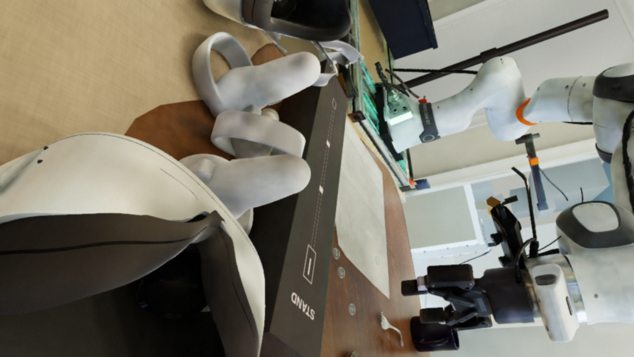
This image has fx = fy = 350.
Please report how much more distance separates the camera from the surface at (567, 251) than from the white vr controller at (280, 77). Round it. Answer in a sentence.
The difference in camera distance, the surface at (567, 251) minus the white vr controller at (280, 77), is 17 cm.

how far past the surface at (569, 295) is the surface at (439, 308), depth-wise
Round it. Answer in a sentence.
The surface at (439, 308) is more remote from the camera than the surface at (569, 295) by 14 cm.

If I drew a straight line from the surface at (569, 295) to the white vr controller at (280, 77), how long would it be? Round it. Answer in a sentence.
The actual distance between the surface at (569, 295) and the white vr controller at (280, 77) is close to 42 cm.

